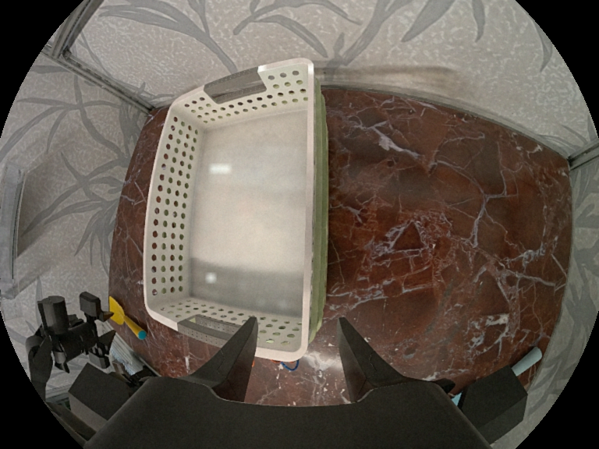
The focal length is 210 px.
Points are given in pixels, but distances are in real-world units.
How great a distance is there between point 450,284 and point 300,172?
257mm

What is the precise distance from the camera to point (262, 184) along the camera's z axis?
10.50 inches

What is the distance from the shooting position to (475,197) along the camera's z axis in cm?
24.2

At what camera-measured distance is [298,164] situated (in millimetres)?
256

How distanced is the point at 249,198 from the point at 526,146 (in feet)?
1.603

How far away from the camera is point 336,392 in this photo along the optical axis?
265 mm

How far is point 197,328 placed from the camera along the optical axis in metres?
0.184

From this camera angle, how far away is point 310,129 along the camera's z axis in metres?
0.169

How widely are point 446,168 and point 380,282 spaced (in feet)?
0.641

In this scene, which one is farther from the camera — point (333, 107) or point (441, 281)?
point (333, 107)

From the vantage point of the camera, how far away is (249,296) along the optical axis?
25.5cm

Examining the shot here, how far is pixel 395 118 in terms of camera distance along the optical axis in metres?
0.289

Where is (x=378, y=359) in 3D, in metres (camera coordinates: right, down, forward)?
(0.037, 0.063, 0.082)

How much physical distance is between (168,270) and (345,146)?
0.311 m

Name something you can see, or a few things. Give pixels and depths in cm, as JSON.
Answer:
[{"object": "green basket", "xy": [316, 283], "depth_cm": 18.3}, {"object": "white basket", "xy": [274, 198], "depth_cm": 26.0}]

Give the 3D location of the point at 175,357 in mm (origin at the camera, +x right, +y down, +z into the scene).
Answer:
(-278, 297, 359)

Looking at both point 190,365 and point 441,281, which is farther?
point 190,365

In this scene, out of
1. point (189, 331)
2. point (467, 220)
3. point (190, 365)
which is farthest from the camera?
point (190, 365)
